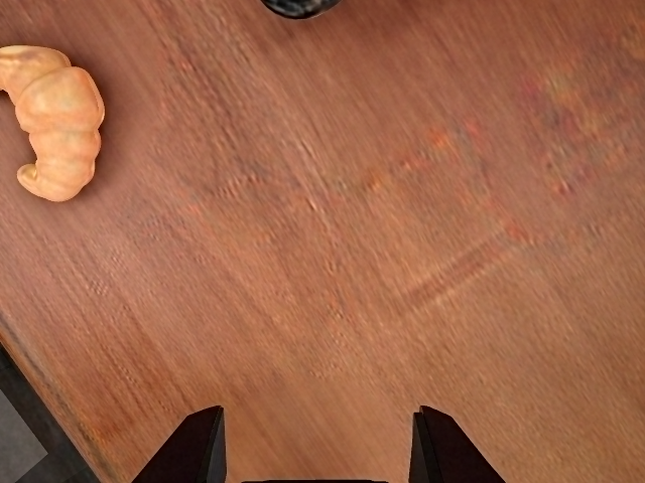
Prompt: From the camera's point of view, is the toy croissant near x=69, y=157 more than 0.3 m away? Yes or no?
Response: No.

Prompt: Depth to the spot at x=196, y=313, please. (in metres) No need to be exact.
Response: 0.24 m.

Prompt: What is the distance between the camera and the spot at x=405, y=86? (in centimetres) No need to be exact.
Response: 22 cm.

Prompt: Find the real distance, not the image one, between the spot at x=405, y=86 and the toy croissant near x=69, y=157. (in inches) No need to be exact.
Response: 5 in.

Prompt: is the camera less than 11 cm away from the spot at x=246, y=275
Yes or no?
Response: No.

